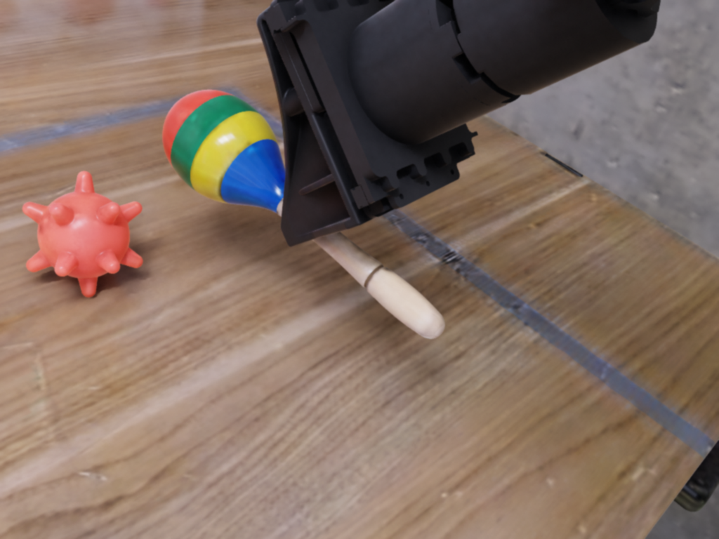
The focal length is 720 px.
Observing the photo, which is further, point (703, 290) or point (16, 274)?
point (703, 290)

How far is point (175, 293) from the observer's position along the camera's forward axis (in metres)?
0.447

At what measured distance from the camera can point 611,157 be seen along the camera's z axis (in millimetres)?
675

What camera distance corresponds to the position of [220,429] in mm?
379

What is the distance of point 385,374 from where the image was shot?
17.14 inches

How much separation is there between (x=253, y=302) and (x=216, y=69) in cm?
32.3

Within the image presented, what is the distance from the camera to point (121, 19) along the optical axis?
0.724 meters

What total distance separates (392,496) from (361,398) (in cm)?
6.4

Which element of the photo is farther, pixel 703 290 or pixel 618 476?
pixel 703 290

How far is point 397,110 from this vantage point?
286 millimetres

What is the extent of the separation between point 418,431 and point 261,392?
0.092 meters

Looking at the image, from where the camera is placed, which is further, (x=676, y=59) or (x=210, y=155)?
(x=676, y=59)

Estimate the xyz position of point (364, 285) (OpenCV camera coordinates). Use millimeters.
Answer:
(3, 8, 363)

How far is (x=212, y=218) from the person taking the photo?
51.3cm

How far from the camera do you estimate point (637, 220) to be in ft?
2.131

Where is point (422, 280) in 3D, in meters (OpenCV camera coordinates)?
(0.045, 0.008, 0.513)

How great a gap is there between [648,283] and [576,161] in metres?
0.172

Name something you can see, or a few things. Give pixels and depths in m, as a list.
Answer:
- multicoloured maraca (222, 144): 0.374 m
- red spiky ball (95, 221): 0.402 m
